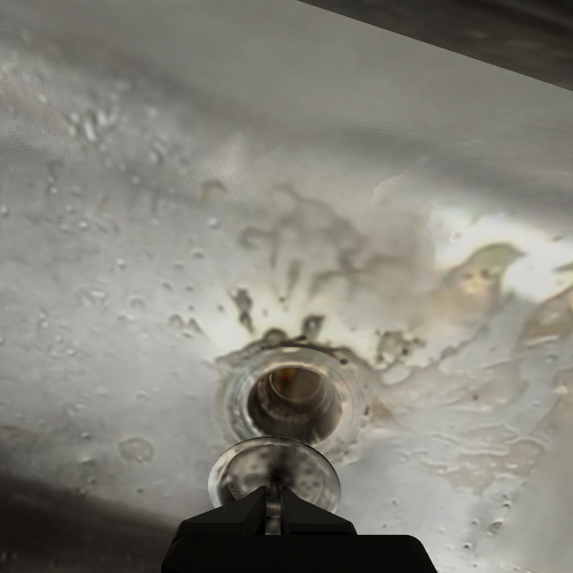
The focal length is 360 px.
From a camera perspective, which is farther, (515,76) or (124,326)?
(124,326)

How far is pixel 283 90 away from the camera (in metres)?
0.130

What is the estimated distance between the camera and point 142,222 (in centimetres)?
19.5

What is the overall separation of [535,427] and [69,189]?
0.994ft

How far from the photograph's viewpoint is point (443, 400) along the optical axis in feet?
0.734

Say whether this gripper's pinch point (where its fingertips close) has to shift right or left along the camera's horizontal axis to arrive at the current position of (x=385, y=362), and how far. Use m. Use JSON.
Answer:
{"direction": "right", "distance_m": 0.066}

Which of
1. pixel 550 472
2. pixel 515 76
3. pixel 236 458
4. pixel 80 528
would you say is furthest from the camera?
pixel 80 528

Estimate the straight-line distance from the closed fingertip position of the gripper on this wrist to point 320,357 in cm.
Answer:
8.1

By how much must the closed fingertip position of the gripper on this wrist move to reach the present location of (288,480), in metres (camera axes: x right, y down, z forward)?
(0.007, -0.008, 0.002)

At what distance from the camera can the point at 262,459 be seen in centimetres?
17.4

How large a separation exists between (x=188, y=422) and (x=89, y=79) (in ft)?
0.658

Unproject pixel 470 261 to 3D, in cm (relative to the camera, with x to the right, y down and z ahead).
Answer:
(9.6, -1.3, 18.9)

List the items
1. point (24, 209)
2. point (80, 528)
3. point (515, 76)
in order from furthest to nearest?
point (80, 528) > point (24, 209) > point (515, 76)

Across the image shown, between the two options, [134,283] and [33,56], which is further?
[134,283]

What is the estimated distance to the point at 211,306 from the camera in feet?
0.697

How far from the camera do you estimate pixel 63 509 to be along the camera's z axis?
25.7 centimetres

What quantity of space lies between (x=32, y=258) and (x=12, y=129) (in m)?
0.067

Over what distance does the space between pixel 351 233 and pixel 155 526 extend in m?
0.246

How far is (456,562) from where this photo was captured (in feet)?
0.848

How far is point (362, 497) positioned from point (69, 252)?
245mm

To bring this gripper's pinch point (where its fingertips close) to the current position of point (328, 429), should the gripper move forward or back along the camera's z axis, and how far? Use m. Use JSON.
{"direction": "forward", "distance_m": 0.068}

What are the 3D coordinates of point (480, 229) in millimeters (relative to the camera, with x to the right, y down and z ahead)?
(96, -28, 179)

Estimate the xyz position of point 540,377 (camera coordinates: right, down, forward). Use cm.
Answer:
(14.9, 5.3, 21.2)

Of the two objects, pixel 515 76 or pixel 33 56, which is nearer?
pixel 515 76

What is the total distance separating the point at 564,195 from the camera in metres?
0.149

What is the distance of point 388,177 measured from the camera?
0.551 ft

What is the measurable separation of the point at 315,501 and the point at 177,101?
7.87 inches
